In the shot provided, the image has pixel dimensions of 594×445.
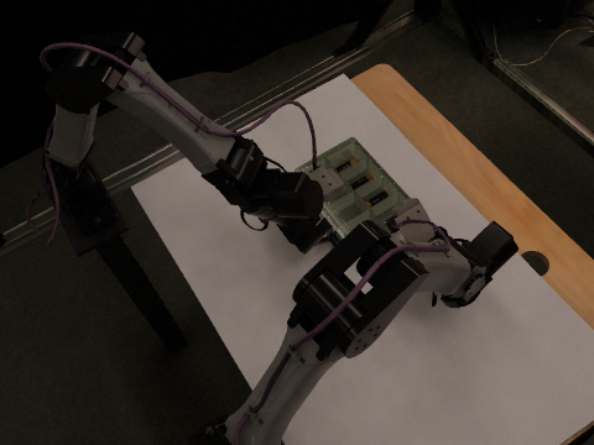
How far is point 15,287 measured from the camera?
6.551 feet

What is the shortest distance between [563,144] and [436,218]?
1100 mm

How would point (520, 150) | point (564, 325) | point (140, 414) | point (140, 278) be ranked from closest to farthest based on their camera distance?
point (564, 325), point (140, 278), point (140, 414), point (520, 150)

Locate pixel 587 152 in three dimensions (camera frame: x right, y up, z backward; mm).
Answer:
(900, 217, -2032)

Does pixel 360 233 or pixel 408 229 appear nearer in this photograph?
pixel 360 233

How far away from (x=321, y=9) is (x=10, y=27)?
41.38 inches

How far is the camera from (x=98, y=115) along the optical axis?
91.62 inches

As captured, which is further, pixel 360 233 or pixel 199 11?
pixel 199 11

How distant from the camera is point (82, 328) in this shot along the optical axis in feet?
6.229

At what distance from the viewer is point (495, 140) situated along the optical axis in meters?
2.096

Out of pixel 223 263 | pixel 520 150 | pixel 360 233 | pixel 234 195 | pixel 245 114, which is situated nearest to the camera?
pixel 360 233

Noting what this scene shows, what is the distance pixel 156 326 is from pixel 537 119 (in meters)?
1.365

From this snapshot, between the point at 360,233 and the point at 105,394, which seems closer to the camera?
the point at 360,233

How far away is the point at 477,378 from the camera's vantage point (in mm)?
1005

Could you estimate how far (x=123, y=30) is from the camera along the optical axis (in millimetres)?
2046

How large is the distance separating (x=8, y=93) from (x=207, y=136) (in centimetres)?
134.2

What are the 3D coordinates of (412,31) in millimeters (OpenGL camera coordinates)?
(423, 700, -2397)

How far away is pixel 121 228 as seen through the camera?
120.4 cm

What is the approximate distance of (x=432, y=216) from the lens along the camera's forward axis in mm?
1166

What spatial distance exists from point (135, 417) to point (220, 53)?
1256 millimetres

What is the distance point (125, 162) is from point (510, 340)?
5.069 feet

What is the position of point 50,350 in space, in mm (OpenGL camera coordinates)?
(-707, -367, -1872)

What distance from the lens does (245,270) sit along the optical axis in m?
1.147
